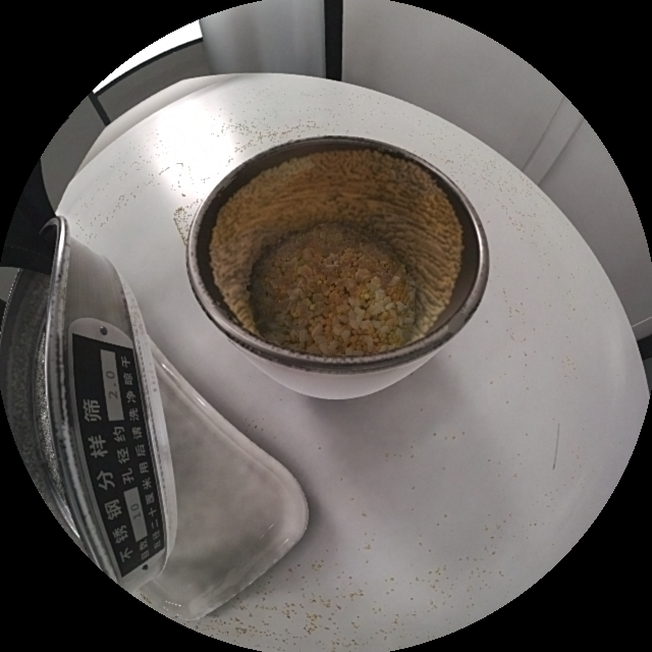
Q: How far into the scene is pixel x=433, y=551, counting from the camera?
1: 4.2 inches 2: 2.9 inches
A: 2
Q: Who is nearer to the camera, the granule @ x=280, y=320 or pixel x=518, y=413?
1: the granule @ x=280, y=320 2: pixel x=518, y=413
A: 1
Q: Compared with pixel x=228, y=398, is the grains @ x=337, y=299 closer to the camera?
1: Yes 2: No
A: 1
